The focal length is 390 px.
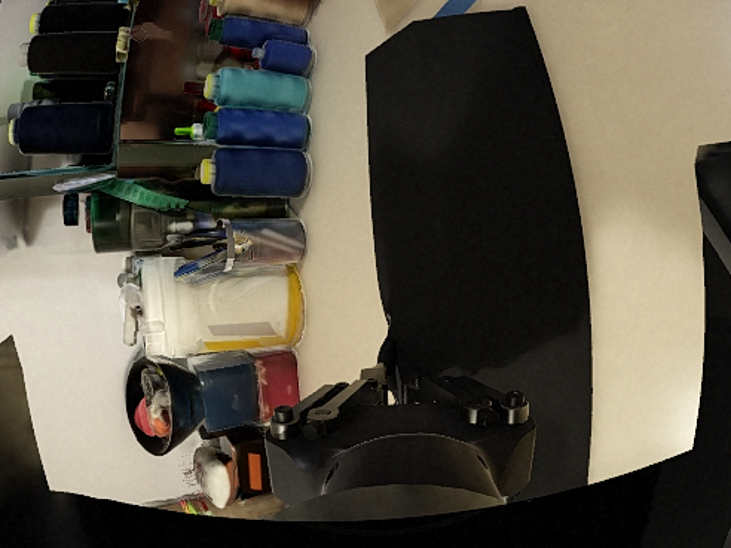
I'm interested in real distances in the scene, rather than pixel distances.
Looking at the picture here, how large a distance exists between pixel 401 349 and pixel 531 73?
7.03 inches

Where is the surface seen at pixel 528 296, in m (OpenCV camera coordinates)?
(0.083, 0.011, 0.187)

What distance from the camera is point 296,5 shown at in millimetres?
375

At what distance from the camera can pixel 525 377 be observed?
188 millimetres

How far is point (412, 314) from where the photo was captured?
22.4 cm

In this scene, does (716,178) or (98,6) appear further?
(98,6)

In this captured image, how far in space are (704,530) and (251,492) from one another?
55.2 centimetres

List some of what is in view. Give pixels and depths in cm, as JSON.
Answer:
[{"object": "navy thread spool", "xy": [54, 132], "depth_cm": 28.0}, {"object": "small blue thread spool", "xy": [283, 57], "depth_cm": 36.2}]

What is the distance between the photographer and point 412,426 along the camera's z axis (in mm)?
124

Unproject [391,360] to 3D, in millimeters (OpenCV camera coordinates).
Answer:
(15, 51, 229)

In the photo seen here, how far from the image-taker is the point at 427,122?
0.20 m

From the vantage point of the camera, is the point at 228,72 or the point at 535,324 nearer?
the point at 535,324

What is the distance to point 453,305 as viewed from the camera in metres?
0.20

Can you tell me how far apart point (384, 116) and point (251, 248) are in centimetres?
22.1

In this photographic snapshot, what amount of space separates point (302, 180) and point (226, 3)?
223mm

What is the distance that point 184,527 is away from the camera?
14 millimetres

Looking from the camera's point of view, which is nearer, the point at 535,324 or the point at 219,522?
the point at 219,522

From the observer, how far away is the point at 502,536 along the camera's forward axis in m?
0.01
